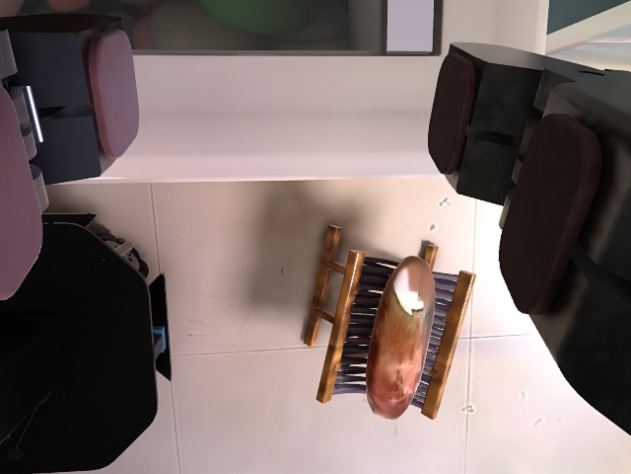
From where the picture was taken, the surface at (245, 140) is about 261 mm away.
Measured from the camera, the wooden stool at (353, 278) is 872 mm away.
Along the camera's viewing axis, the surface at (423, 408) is 955 mm out.
